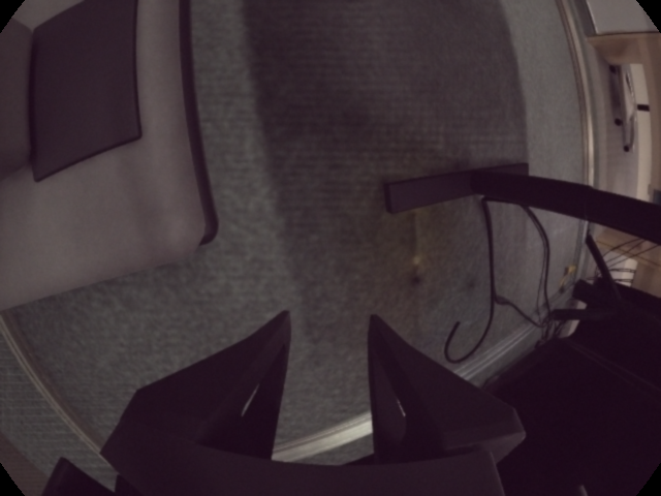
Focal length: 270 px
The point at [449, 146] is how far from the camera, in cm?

54.2

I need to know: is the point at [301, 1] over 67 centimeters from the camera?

no

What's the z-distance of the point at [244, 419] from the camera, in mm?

81

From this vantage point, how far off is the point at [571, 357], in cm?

85.7

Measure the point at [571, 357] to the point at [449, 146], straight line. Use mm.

1201

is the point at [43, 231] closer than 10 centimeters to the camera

no

